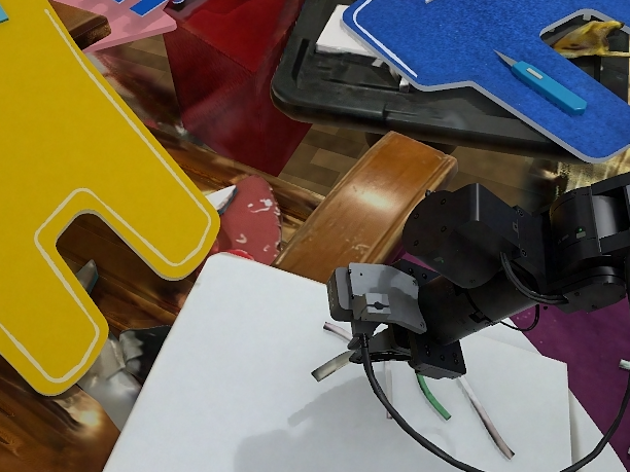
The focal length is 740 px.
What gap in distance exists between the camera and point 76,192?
3.432ft

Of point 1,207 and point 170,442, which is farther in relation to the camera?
point 1,207

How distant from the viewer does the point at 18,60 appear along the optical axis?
108.0cm

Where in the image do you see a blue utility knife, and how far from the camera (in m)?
(572,106), 1.083 m

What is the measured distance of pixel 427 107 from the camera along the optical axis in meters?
1.136

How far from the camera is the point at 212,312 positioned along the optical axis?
2.648 feet

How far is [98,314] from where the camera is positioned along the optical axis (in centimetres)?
99.7

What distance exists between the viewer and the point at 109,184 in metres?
1.073

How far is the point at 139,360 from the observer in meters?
1.012

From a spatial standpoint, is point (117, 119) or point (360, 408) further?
point (117, 119)

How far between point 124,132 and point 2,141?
0.179 meters

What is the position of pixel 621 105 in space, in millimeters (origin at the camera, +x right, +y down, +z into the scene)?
(431, -184, 1095)

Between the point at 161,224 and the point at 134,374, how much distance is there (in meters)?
0.224

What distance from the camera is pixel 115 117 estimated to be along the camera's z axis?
1.116 metres

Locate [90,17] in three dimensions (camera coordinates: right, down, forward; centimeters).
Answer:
(-37.0, -35.9, 119.9)

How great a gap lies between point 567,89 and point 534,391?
52.2 cm

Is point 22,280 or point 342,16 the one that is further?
point 342,16

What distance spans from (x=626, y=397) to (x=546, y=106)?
2.056 ft
